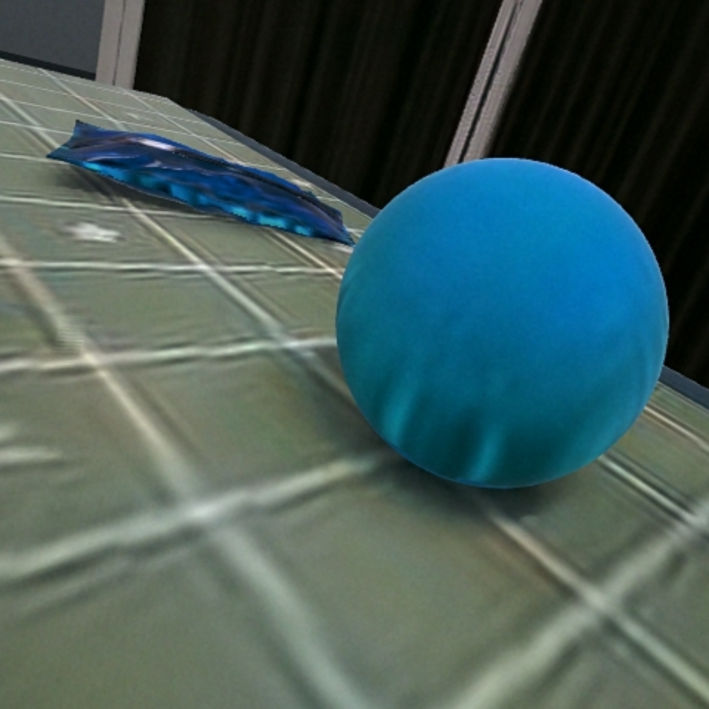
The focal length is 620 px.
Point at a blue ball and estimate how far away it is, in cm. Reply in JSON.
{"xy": [489, 337], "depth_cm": 9.7}
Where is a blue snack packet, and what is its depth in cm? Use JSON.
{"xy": [281, 211], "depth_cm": 24.4}
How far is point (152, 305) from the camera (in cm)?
15.4
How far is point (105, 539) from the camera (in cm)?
8.5
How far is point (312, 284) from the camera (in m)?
0.205
